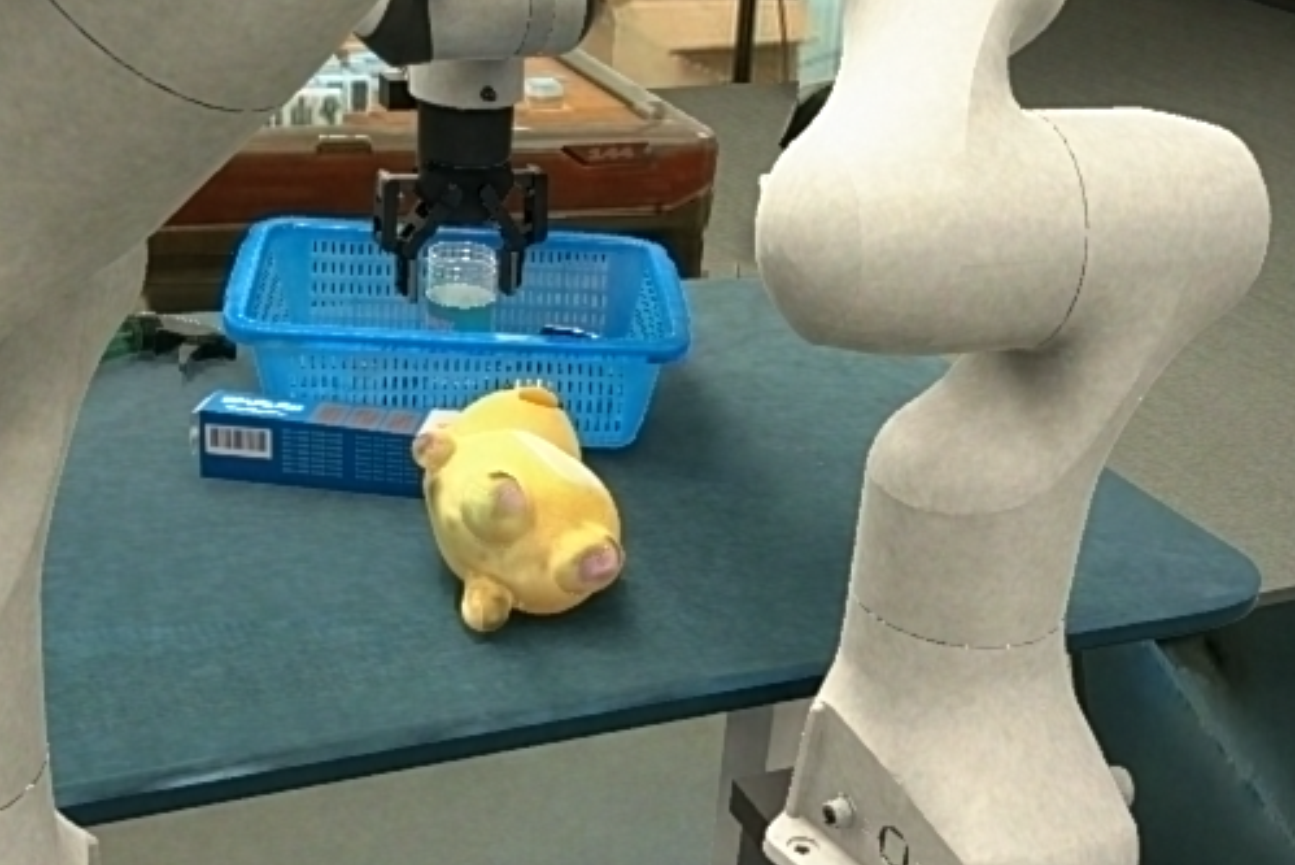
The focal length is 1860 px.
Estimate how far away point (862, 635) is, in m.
0.94
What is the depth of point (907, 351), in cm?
83.4
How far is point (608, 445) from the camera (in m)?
1.45
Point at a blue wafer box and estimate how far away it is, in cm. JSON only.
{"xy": [268, 435], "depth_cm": 132.5}
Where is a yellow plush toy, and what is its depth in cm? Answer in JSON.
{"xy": [499, 463], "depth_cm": 116.6}
